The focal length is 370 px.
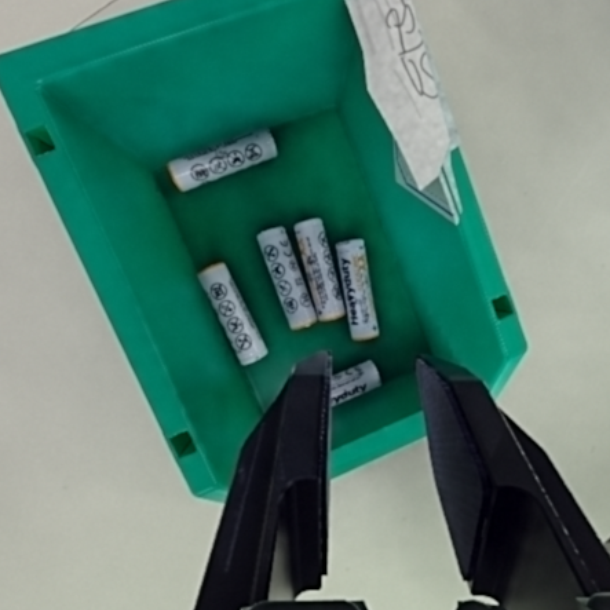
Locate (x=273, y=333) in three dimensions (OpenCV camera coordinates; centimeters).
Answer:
(-1.3, 1.6, 19.2)

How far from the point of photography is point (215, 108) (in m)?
0.15

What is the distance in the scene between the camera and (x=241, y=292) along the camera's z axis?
191 millimetres

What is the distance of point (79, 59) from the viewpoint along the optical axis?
112 millimetres

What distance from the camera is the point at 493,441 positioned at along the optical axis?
0.188ft

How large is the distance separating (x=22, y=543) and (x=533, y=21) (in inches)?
15.06

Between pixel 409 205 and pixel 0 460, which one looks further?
pixel 0 460

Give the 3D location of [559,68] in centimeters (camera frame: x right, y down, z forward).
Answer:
(14.4, -13.1, 19.0)

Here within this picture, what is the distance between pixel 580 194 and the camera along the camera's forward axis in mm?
194

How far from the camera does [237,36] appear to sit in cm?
11.9

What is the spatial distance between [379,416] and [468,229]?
0.09 metres

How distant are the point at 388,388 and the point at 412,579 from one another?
11.9 cm

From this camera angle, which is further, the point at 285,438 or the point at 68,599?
the point at 68,599

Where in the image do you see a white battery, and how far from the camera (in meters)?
[270,241], 0.175 meters

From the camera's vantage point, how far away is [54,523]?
0.657ft

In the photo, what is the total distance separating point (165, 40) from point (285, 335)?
12.7cm

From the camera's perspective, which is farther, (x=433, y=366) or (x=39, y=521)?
(x=39, y=521)

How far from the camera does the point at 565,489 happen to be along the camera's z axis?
0.180 feet
